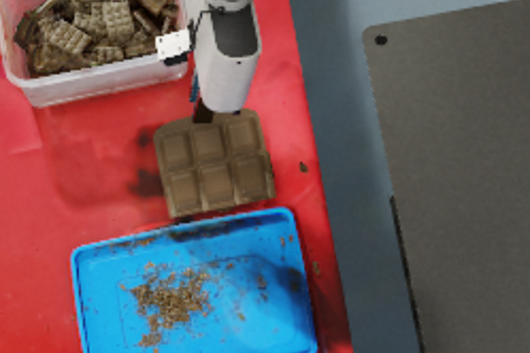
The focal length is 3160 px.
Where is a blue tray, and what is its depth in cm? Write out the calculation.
Position in the image: (245, 315)
Endpoints: (76, 322), (306, 281)
Span in the image = sqrt((306 - 76)^2 + (322 - 281)^2) = 234 px
Real span ≈ 23.2 cm
Depth = focal length * real span / span in the image = 3160 * 23.2 / 234 = 313.3 cm
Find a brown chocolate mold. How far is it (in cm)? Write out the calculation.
Position in the image: (209, 175)
Endpoints: (159, 173), (267, 152)
Span in the image = sqrt((267 - 159)^2 + (173 - 152)^2) = 110 px
Real span ≈ 11.1 cm
Depth = focal length * real span / span in the image = 3160 * 11.1 / 110 = 318.9 cm
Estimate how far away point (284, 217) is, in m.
3.18
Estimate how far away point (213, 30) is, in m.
3.03
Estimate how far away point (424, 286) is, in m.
3.17
